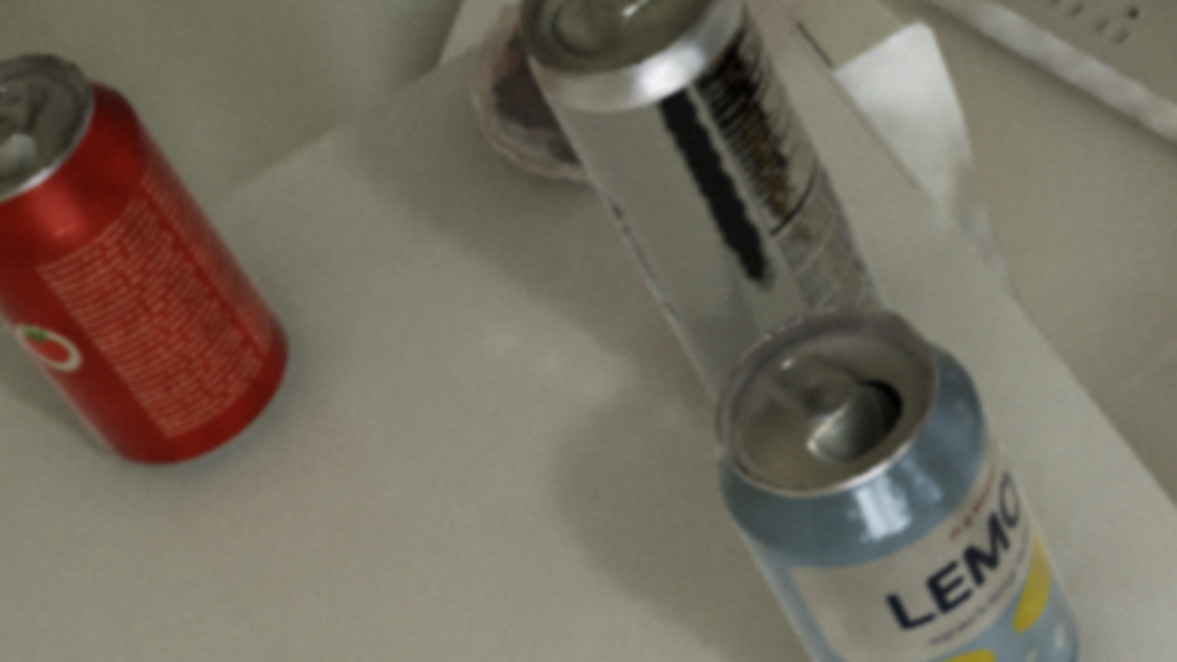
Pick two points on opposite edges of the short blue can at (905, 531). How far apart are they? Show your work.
True size ≈ 6.4 cm
Endpoints: (774, 597), (1014, 477)
Size in the image = √((1014 − 774)² + (597 − 477)²) = 268 px
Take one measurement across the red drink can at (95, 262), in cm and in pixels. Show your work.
True size ≈ 6.5 cm
Endpoints: (6, 325), (195, 193)
Size in the image = √((195 − 6)² + (325 − 193)²) = 231 px
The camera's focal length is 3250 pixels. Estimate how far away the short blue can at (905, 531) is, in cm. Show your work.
Distance from the camera = focal length × true size ÷ size in the image = 3250 × 6.4 ÷ 268 = 77.6 cm
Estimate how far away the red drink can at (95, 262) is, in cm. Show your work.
Distance from the camera = focal length × true size ÷ size in the image = 3250 × 6.5 ÷ 231 = 91.5 cm
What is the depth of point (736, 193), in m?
0.83
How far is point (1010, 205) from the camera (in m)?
1.37
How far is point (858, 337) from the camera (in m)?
0.77
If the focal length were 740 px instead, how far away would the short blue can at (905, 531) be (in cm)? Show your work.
Distance from the camera = focal length × true size ÷ size in the image = 740 × 6.4 ÷ 268 = 17.7 cm
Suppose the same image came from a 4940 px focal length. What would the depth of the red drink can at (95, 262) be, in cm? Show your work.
Distance from the camera = focal length × true size ÷ size in the image = 4940 × 6.5 ÷ 231 = 139.0 cm
